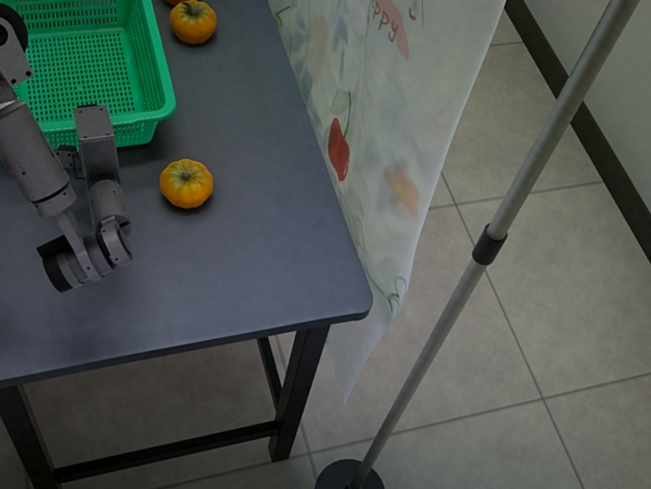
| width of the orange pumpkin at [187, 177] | 8 centimetres |
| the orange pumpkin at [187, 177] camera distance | 123 centimetres |
